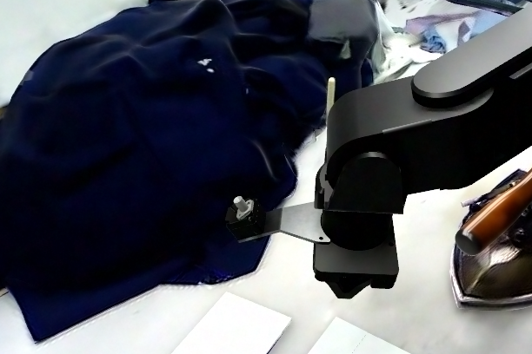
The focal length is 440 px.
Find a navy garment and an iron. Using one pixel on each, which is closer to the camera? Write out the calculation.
Navy garment: pixel (45, 324), depth ≈ 53.5 cm
Iron: pixel (522, 252), depth ≈ 48.5 cm
Depths: 48.5 < 53.5
Closer: iron
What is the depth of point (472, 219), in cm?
41.6
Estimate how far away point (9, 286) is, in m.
0.58
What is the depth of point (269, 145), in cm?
64.8
